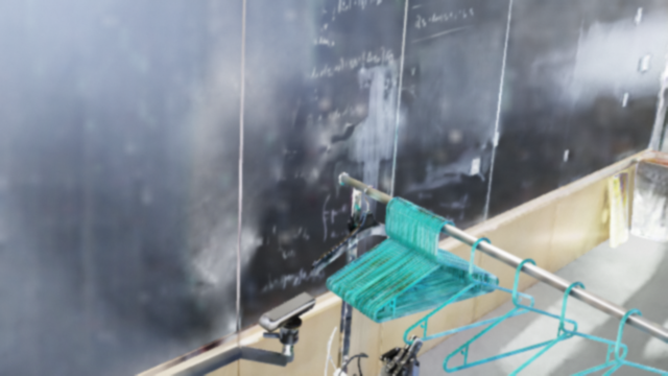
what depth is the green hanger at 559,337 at 166 centimeters
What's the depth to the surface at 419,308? 200 centimeters
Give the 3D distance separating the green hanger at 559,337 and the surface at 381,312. 47 centimeters
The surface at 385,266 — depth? 205 centimeters
